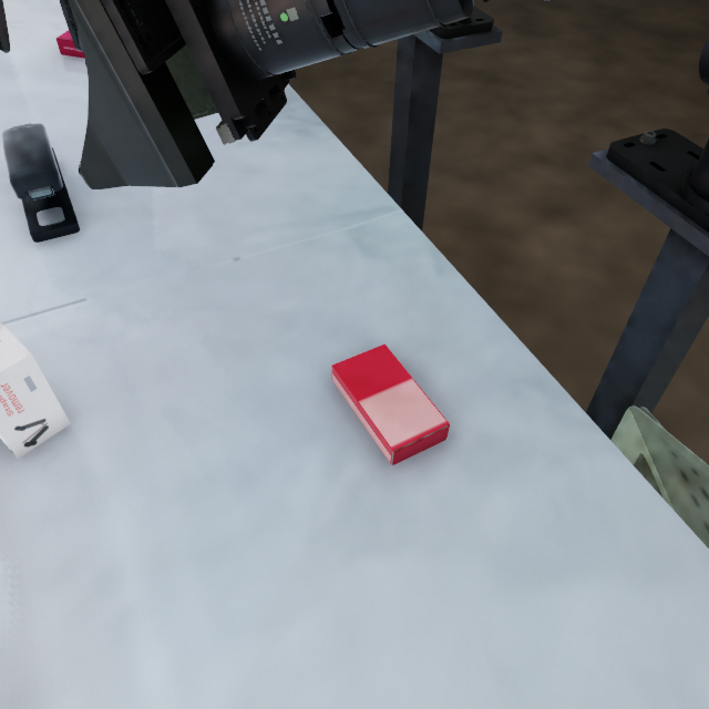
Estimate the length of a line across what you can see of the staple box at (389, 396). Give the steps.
True size ≈ 3.8 cm
Opposite edges: (359, 418), (413, 380)
Apparent size = √((413 − 359)² + (418 − 380)²) = 66 px
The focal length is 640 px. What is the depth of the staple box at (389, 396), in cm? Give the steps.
Depth = focal length × true size / apparent size = 640 × 3.8 / 66 = 36.8 cm
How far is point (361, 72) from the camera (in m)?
2.035
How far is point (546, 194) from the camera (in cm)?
158.4
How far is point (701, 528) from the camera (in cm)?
40.1
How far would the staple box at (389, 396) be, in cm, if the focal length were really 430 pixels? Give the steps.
Depth = focal length × true size / apparent size = 430 × 3.8 / 66 = 24.8 cm
